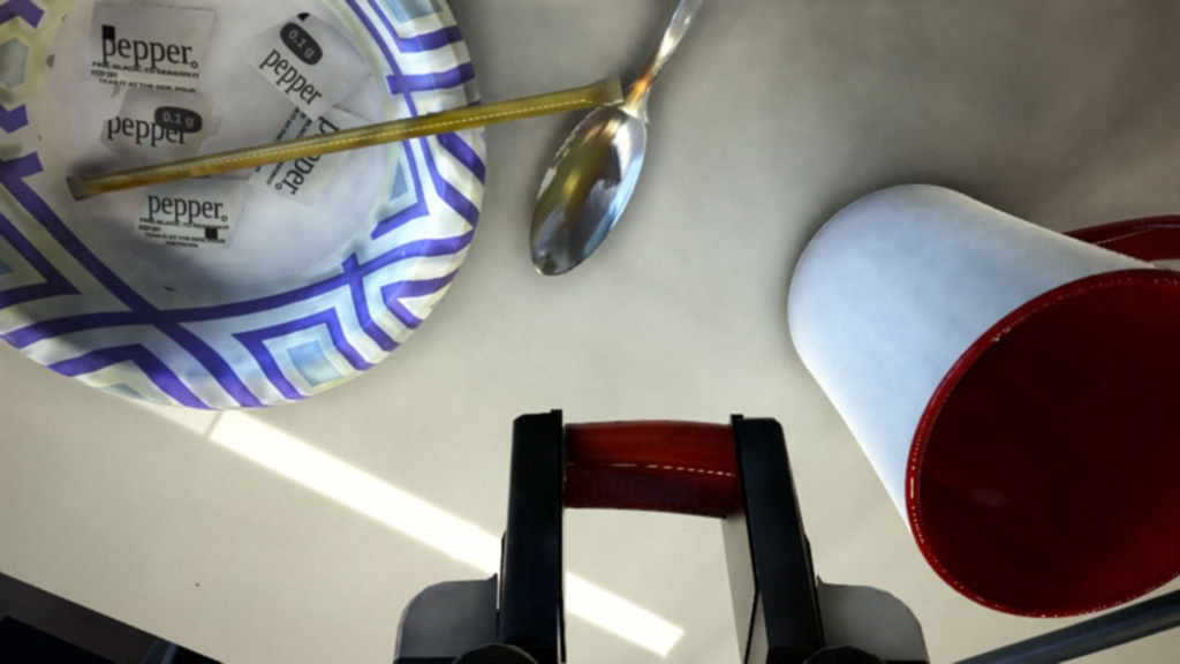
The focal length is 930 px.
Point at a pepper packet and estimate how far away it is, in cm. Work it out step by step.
Position in the image: (158, 42)
Edges: (88, 38), (204, 53)
Size in the image = sqrt((204 - 88)^2 + (53 - 38)^2) = 117 px
Actual size: about 3.1 cm
Distance = focal length * actual size / size in the image = 930 * 3.1 / 117 = 24.6 cm
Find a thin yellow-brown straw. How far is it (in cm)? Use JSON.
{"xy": [433, 125], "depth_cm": 23.8}
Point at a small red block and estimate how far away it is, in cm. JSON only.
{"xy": [634, 460], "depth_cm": 13.1}
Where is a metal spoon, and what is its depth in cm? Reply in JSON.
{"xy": [582, 161], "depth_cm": 28.6}
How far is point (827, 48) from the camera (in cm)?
28.3
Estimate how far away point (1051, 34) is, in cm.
28.8
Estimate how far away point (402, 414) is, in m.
0.314
